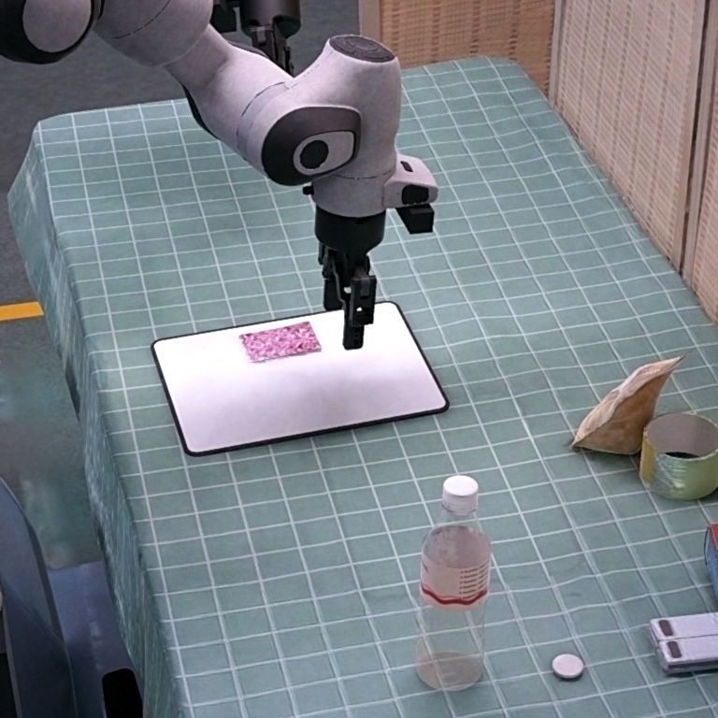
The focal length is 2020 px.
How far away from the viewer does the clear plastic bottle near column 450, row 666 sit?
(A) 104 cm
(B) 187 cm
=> (B)
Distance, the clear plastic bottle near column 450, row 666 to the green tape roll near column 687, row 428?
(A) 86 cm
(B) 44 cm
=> (B)
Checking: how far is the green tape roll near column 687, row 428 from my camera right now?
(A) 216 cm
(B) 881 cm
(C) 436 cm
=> (A)
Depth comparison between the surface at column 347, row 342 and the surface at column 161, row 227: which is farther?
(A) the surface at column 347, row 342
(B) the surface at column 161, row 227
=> (B)
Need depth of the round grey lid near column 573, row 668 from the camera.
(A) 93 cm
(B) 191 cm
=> (B)
